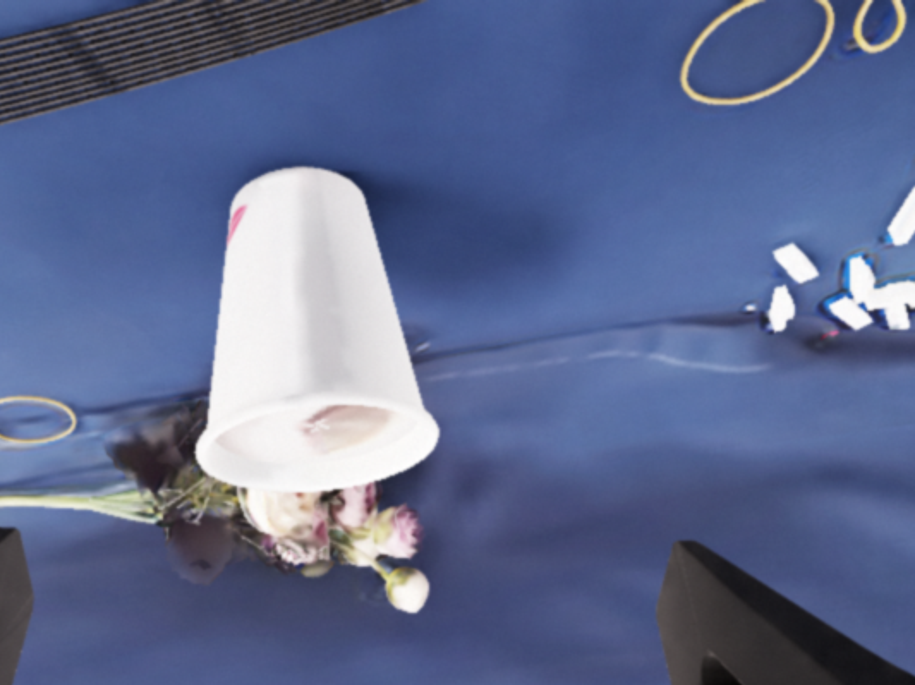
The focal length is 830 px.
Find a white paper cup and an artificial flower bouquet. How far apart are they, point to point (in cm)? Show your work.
White paper cup: at (309, 299), depth ≈ 23.9 cm
Artificial flower bouquet: at (201, 500), depth ≈ 37.7 cm
Offset in the image plane ≈ 10.2 cm
Depth offset = 37.7 − 23.9 = 13.8 cm
Straight-line distance = √(offset in the image plane² + depth offset²) = √(10.2² + 13.8²) = 17.2 cm
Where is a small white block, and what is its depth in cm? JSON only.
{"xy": [802, 265], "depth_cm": 34.8}
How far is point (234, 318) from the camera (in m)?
0.25
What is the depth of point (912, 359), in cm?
44.8
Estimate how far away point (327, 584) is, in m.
0.51
